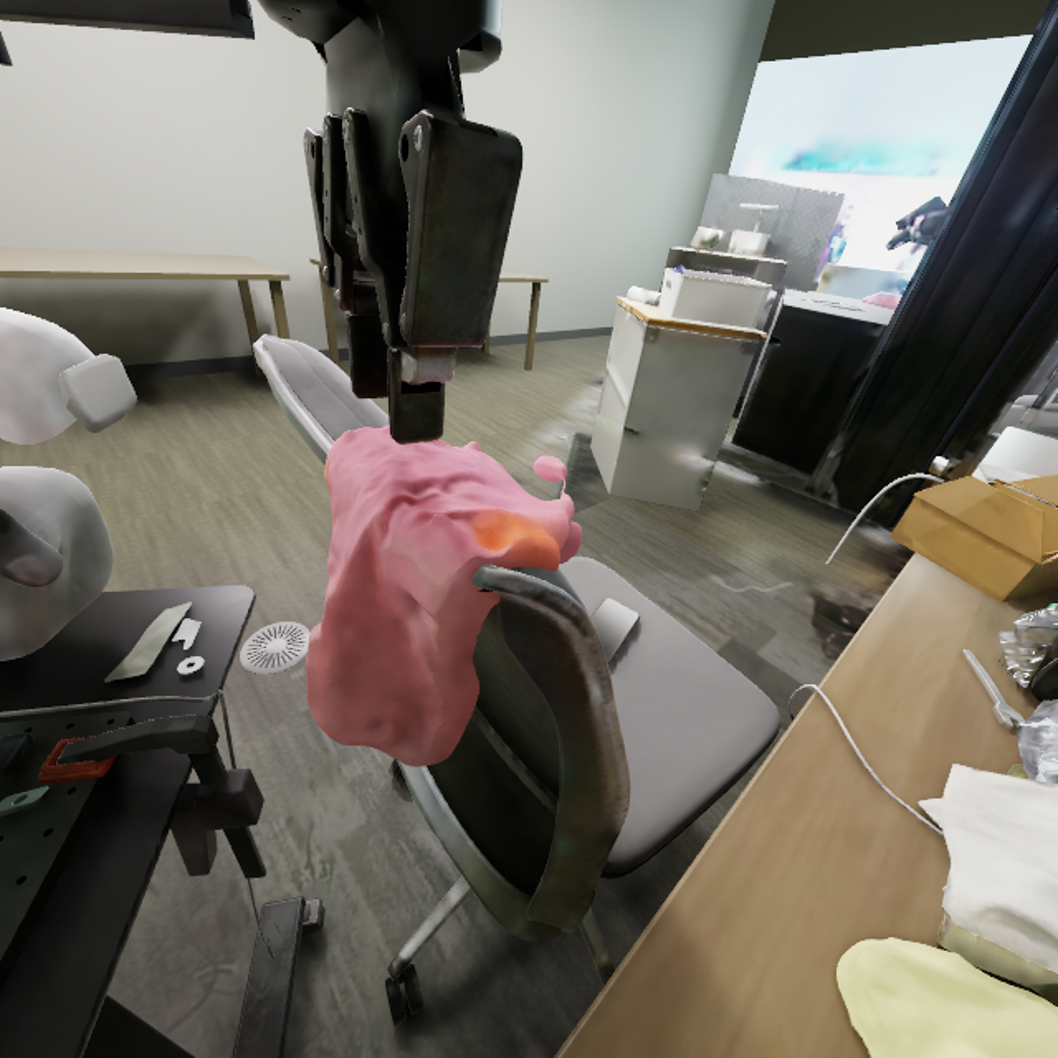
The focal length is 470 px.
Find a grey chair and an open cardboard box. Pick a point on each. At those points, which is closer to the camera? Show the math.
Grey chair: at (637, 736), depth ~ 68.3 cm
Open cardboard box: at (1020, 548), depth ~ 76.4 cm
Comparison: 68.3 < 76.4
Closer: grey chair
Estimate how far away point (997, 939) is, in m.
0.345
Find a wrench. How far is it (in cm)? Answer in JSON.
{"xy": [994, 693], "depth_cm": 61.9}
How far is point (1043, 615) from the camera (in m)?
0.640
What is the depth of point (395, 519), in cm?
21.3
